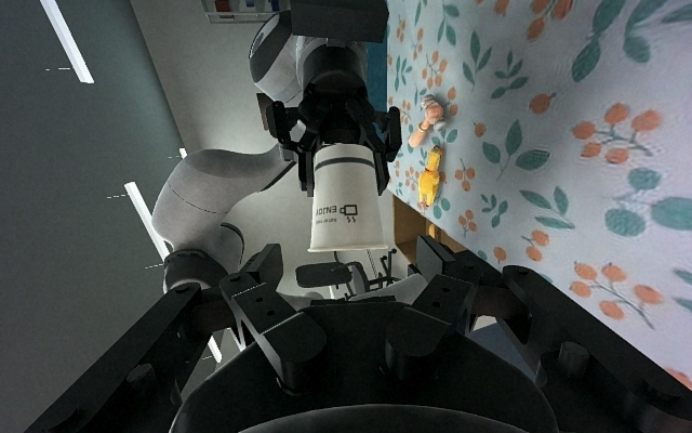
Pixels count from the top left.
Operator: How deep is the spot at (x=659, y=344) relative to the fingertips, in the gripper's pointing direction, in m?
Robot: That'd be 0.049 m.
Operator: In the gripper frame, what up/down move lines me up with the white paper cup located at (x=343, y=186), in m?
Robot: Move the gripper 0.035 m up.
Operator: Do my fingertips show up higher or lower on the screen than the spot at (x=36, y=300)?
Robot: The fingertips are higher in the picture.
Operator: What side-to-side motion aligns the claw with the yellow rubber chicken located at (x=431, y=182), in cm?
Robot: 19.5 cm right, approximately.
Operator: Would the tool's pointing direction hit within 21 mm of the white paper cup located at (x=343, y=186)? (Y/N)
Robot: N
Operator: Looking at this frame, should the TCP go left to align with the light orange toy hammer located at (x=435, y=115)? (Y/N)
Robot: N
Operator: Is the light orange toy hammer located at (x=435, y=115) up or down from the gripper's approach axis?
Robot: Move the gripper up.
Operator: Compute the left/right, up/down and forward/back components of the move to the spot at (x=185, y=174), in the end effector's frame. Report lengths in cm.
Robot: The fingertips will meet the spot at (x=185, y=174) after a gripper-frame move of 25.4 cm left, 2.4 cm up and 23.7 cm forward.
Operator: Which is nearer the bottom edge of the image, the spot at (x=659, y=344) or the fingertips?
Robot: The spot at (x=659, y=344) is closer to the bottom edge than the fingertips.
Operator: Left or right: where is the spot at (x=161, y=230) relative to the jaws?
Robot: Left, that's it.
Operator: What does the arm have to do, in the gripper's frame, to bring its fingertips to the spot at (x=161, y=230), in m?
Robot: The gripper should go 0.315 m left, 0.070 m down and 0.241 m forward.
